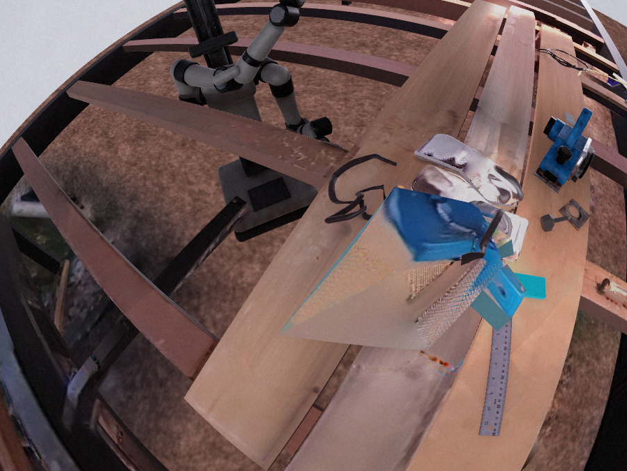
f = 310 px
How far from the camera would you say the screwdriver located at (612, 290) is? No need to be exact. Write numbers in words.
forty-three centimetres
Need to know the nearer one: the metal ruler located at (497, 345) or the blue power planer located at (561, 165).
the metal ruler
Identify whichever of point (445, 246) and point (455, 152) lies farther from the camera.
point (455, 152)
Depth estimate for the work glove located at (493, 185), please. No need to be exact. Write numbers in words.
forty-nine centimetres
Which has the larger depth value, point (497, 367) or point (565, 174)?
point (565, 174)
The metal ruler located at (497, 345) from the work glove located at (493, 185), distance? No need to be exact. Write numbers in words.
twenty-nine centimetres
